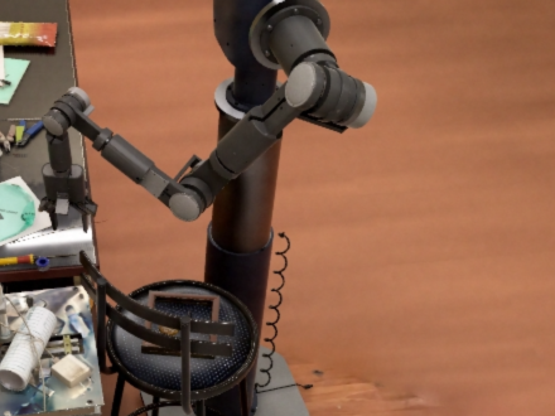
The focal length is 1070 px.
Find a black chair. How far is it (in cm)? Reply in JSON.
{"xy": [226, 372], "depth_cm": 250.5}
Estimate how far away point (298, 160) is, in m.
4.297
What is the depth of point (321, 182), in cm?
420.9
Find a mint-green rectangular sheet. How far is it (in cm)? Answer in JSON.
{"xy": [10, 69], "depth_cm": 302.2}
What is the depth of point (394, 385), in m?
3.503
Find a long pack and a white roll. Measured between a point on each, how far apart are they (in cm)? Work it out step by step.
Long pack: pixel (6, 33), depth ≈ 310.3 cm
White roll: pixel (18, 361), depth ≈ 221.1 cm
Offset in the image plane ≈ 88.2 cm
Depth offset = 310.3 − 221.1 = 89.2 cm
Straight-line distance = √(offset in the image plane² + depth offset²) = √(88.2² + 89.2²) = 125.4 cm
